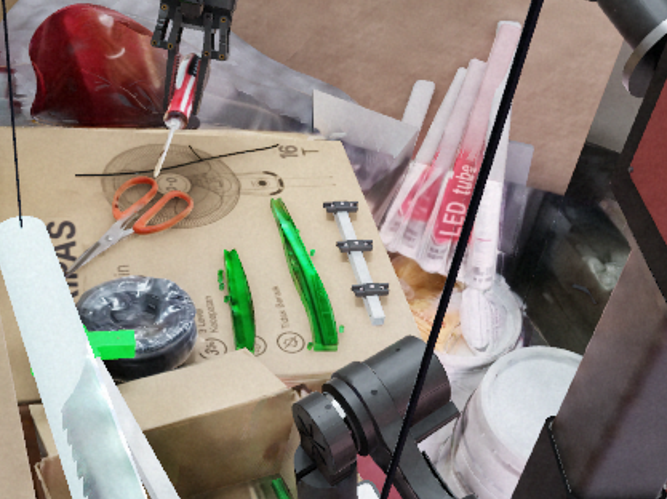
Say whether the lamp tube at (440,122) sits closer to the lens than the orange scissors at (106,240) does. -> No
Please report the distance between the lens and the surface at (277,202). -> It's about 1.40 m away.
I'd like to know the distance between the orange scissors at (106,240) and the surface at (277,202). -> Estimated: 0.25 m.
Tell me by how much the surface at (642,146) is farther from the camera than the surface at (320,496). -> The surface at (642,146) is farther by 0.43 m.
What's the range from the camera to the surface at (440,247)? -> Estimated at 1.99 m.
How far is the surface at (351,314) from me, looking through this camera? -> I'd estimate 1.26 m.
